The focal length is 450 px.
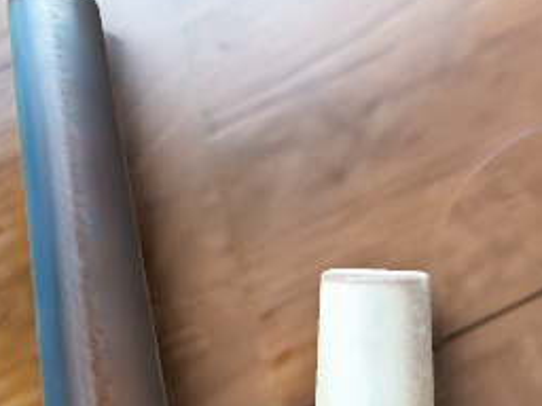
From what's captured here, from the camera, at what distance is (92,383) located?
0.395 feet

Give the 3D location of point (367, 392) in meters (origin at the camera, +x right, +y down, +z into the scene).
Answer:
(0.022, 0.039, 0.100)

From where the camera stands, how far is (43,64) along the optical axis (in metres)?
0.140

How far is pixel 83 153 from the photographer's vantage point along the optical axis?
5.32 inches

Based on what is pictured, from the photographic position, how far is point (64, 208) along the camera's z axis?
130 millimetres

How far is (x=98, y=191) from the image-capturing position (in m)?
0.134

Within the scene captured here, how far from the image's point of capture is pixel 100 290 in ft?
0.415

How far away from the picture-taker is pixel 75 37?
5.70 inches

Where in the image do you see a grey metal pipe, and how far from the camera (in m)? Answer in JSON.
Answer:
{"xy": [98, 271], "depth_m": 0.127}

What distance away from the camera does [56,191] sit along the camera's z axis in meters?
0.131

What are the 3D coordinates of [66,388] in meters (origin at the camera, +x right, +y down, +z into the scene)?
(-0.044, 0.040, 0.121)
